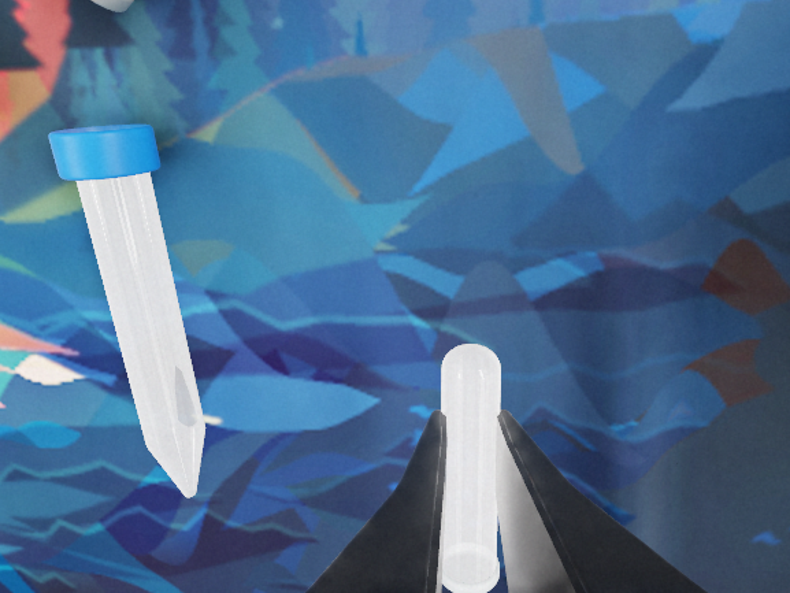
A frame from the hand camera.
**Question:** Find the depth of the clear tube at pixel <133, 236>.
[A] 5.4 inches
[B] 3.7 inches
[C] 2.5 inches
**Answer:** [A]

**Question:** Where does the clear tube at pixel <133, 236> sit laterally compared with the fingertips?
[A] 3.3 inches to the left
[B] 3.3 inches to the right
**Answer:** [A]

